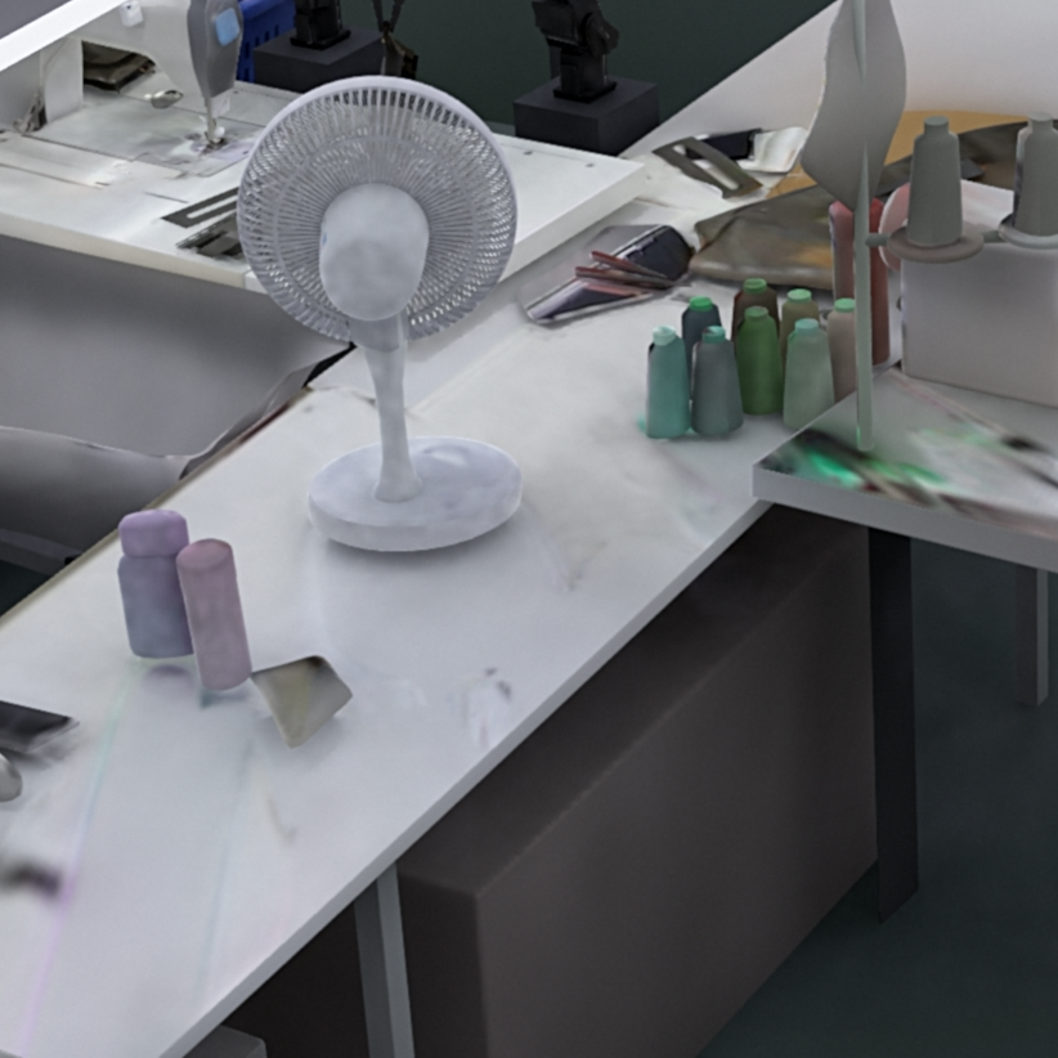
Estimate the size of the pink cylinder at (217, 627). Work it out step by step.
Physical size ≈ 15.7 cm
Edges: (201, 539), (229, 689)
Apparent size = √((229 − 201)² + (689 − 539)²) = 153 px
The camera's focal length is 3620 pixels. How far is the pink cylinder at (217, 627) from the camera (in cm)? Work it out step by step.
Depth = focal length × physical size ÷ apparent size = 3620 × 15.7 ÷ 153 = 371.5 cm
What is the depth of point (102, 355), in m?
4.576
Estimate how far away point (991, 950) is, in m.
4.278
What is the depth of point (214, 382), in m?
4.467
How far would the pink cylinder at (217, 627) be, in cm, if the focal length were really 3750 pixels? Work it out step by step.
Depth = focal length × physical size ÷ apparent size = 3750 × 15.7 ÷ 153 = 384.8 cm
